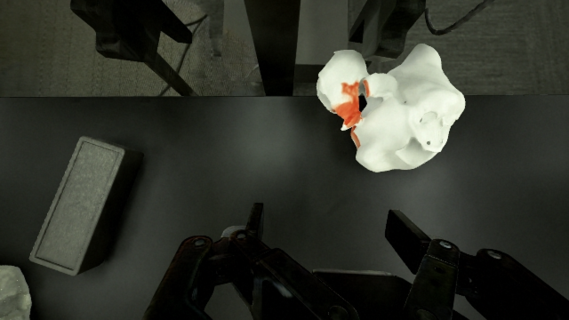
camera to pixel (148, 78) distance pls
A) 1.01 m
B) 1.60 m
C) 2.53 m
A)
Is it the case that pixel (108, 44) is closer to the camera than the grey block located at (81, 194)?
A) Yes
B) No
A)
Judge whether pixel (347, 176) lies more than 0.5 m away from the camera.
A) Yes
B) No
B)
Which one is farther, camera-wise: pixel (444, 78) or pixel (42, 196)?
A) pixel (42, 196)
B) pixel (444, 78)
A)
